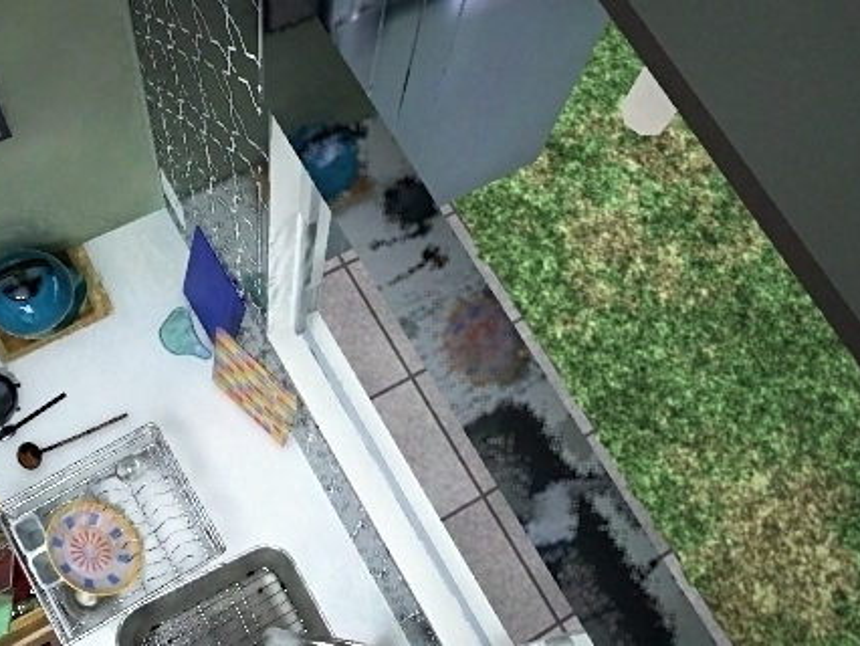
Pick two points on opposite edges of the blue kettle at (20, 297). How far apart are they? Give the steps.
Physical size ≈ 20.1 cm
Edges: (0, 328), (49, 254)
Apparent size = √((49 − 0)² + (328 − 254)²) = 89 px
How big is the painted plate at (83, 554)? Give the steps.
Physical size ≈ 21.5 cm
Edges: (57, 512), (129, 584)
Apparent size = √((129 − 57)² + (584 − 512)²) = 102 px
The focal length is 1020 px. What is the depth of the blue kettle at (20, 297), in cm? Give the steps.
Depth = focal length × physical size / apparent size = 1020 × 20.1 / 89 = 230.4 cm
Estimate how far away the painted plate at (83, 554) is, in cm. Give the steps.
Depth = focal length × physical size / apparent size = 1020 × 21.5 / 102 = 215.0 cm
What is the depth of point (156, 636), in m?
2.45
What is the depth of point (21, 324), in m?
2.30
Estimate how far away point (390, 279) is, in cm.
120.5
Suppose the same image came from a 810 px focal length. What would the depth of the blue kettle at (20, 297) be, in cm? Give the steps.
Depth = focal length × physical size / apparent size = 810 × 20.1 / 89 = 182.9 cm
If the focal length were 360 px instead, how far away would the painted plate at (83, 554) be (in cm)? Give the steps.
Depth = focal length × physical size / apparent size = 360 × 21.5 / 102 = 75.9 cm
